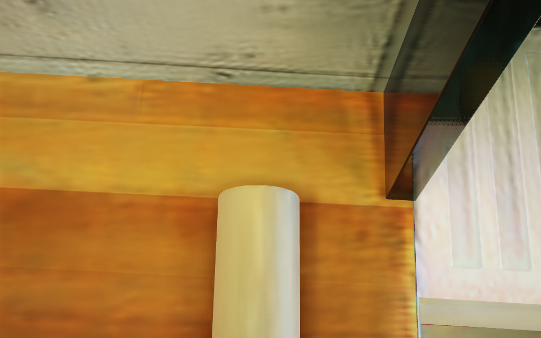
(1) I need to know which is nearer the camera, the long pale wooden cylinder at pixel <259, 277> or pixel <395, 270>.
Solution: The long pale wooden cylinder at pixel <259, 277>
(2) What's the length of the vector from pixel <90, 125> to pixel <388, 61>? A rough figure will do.
Solution: Around 0.12 m
(3) Depth estimate for pixel <388, 61>, please. A rough figure will do.
Solution: Around 0.21 m
